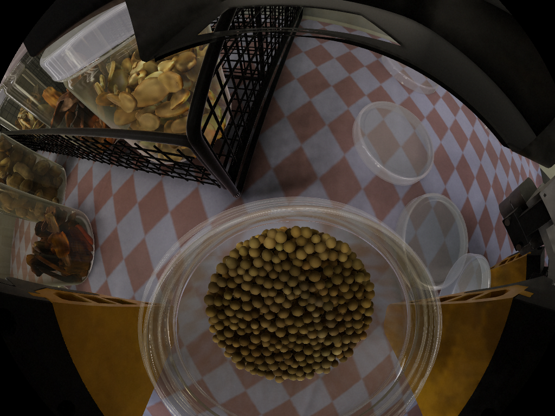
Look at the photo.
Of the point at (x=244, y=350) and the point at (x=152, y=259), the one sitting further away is the point at (x=152, y=259).
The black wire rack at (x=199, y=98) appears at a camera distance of 6.3 cm.
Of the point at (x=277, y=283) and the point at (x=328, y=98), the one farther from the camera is the point at (x=328, y=98).
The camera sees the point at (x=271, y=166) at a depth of 16.6 cm.
